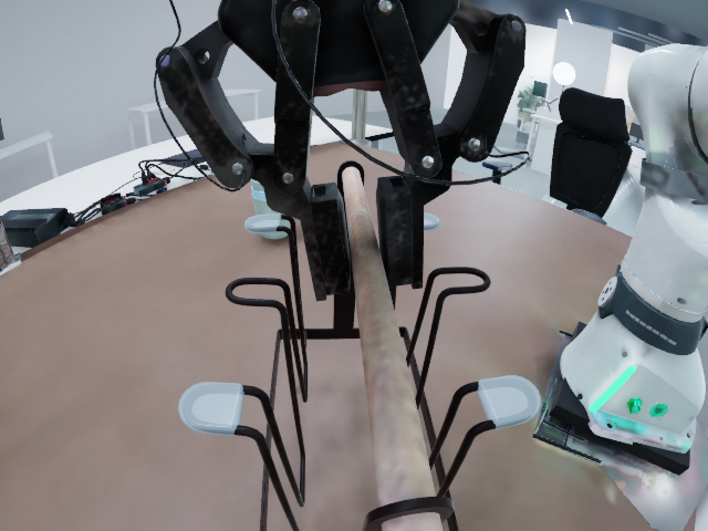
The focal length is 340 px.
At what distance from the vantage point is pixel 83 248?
567mm

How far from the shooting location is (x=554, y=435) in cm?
29.6

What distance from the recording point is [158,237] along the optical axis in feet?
2.01

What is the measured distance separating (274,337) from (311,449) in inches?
6.29

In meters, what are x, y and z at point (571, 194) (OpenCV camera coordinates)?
(1.189, -0.390, 1.588)

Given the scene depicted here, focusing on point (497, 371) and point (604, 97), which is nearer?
point (497, 371)

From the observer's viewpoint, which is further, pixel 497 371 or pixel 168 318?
pixel 168 318

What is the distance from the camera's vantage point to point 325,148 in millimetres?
1166

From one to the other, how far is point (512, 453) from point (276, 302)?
29.2 centimetres

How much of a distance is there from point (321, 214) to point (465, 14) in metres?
0.09

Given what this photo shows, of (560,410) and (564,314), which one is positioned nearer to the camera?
(560,410)

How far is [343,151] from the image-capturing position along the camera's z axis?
3.810ft

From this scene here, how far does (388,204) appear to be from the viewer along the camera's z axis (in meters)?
0.13

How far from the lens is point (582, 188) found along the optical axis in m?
1.51

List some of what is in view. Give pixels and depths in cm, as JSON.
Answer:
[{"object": "black wire rack", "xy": [391, 373], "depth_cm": 8.9}, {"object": "office chair", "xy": [579, 145], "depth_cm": 144.3}]

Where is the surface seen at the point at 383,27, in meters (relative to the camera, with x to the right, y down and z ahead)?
(0.009, -0.074, 0.089)

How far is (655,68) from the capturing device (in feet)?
0.63

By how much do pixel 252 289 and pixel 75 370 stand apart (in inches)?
11.21
